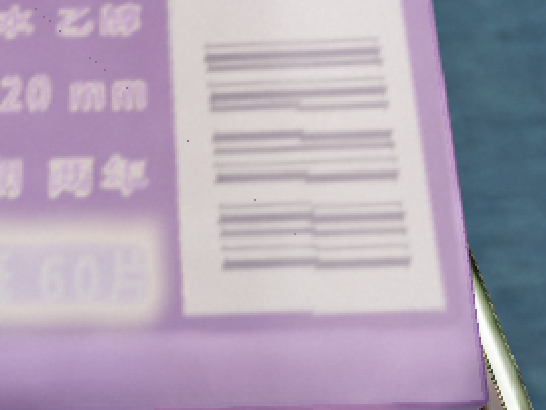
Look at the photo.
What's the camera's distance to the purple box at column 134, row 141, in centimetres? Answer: 13.0cm
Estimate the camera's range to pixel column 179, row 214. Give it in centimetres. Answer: 12.8cm
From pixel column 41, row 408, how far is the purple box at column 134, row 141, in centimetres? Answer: 2.8cm
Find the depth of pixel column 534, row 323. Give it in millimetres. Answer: 232mm
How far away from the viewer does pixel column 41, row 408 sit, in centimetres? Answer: 12.0cm
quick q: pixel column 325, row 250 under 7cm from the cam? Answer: no
